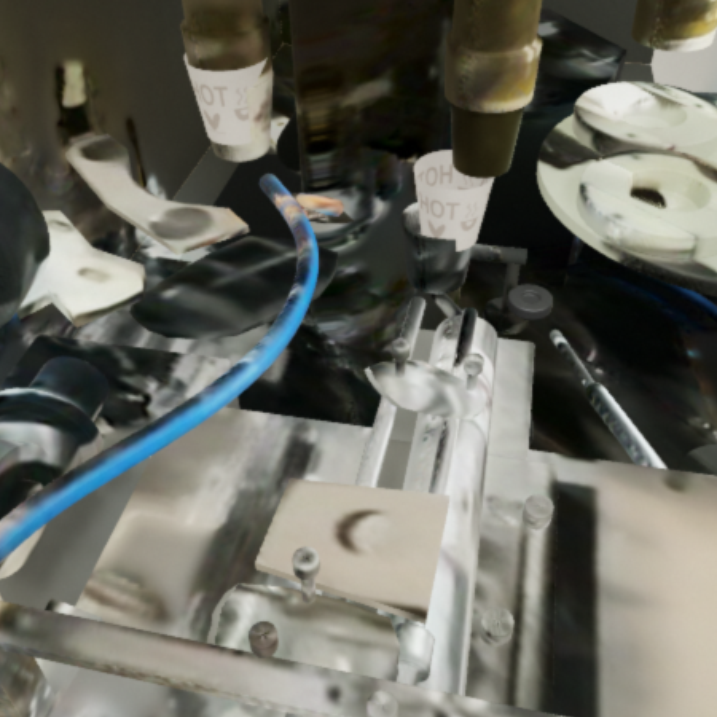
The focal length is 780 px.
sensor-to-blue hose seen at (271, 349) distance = 0.308 metres
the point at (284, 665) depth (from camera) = 0.214 metres
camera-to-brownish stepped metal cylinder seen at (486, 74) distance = 0.379 metres
